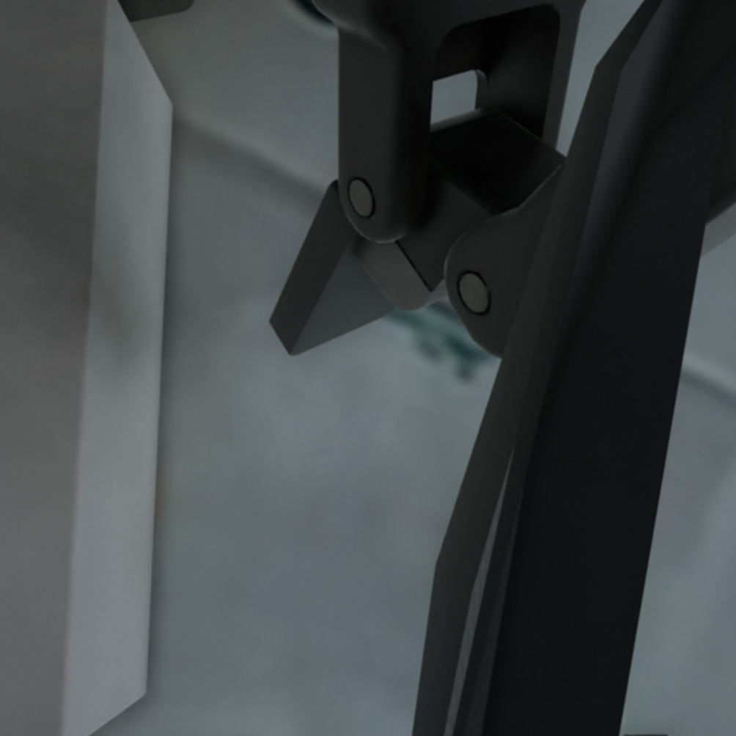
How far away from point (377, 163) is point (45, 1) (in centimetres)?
8.1

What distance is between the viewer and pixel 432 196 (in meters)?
0.101

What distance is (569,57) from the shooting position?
104 millimetres

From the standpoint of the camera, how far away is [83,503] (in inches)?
5.29

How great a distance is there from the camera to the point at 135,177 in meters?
0.162

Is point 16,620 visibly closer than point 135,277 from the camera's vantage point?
Yes

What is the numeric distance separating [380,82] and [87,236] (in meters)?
0.065

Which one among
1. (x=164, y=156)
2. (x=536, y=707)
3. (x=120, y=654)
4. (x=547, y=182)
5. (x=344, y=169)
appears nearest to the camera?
(x=536, y=707)

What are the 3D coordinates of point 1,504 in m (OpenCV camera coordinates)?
(-0.054, 0.020, 0.132)

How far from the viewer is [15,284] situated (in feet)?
0.452

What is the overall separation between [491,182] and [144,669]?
11.9 centimetres

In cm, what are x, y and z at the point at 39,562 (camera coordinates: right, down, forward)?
(-4.8, 2.9, 13.1)

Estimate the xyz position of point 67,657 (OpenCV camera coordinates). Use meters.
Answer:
(-0.043, 0.042, 0.128)

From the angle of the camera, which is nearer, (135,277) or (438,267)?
(438,267)

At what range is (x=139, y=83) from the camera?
164 millimetres

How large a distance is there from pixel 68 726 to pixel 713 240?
0.108m

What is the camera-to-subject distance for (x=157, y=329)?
178 millimetres

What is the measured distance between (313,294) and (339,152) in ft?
0.090

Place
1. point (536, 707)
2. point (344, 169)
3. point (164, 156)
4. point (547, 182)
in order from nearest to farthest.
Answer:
point (536, 707)
point (547, 182)
point (344, 169)
point (164, 156)

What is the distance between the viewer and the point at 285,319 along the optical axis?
0.136 metres

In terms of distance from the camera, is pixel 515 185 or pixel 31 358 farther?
pixel 31 358

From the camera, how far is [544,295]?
34 millimetres
